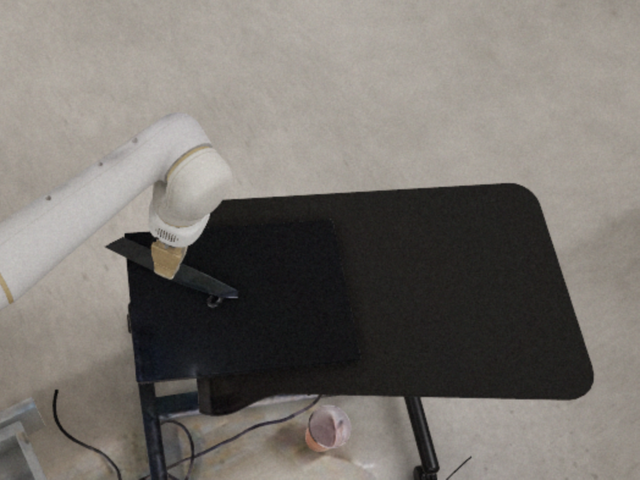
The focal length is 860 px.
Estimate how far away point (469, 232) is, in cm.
155.0
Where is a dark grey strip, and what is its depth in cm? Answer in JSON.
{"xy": [219, 290], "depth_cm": 138.5}
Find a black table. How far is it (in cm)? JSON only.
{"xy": [456, 249], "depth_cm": 153.0}
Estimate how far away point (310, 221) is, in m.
1.491
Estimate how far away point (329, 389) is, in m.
1.383
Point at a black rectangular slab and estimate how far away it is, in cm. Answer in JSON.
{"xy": [302, 277], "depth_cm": 144.1}
